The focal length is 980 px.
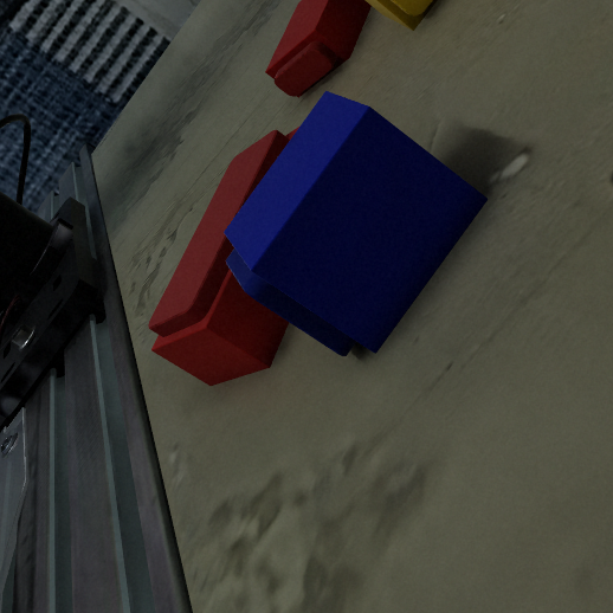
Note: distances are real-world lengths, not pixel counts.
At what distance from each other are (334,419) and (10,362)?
292 mm

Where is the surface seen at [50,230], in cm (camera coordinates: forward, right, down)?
(51.4, -13.3, -4.0)

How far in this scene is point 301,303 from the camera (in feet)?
0.63

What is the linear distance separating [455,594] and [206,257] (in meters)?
0.13

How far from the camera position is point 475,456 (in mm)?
155

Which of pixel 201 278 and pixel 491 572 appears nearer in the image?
pixel 491 572

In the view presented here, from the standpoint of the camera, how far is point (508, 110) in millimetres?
209

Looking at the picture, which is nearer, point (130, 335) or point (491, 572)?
point (491, 572)

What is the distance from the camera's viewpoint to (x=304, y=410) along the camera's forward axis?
213 mm

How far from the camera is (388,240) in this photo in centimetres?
19.3

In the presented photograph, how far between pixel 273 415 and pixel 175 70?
1.476ft

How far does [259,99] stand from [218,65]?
12.8 centimetres

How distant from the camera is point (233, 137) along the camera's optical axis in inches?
15.70

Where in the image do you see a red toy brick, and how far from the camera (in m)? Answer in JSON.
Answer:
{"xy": [311, 45], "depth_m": 0.325}

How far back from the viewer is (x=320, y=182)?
186 millimetres

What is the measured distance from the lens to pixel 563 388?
0.478 ft

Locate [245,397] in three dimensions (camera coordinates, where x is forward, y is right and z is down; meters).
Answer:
(0.243, -0.015, 0.022)
